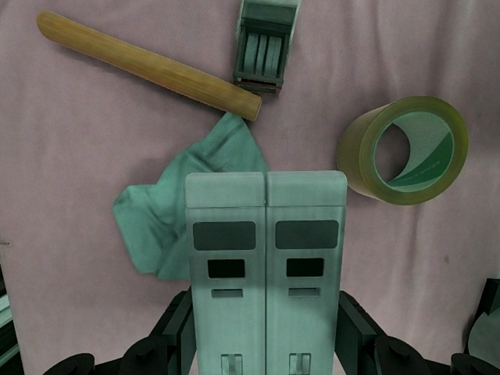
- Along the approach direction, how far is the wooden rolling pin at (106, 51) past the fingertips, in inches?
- 3.7 inches.
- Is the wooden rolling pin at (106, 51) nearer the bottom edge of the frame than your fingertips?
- No.
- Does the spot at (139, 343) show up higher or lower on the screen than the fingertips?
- Lower.
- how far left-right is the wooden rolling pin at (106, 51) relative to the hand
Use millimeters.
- Left: 156 millimeters.
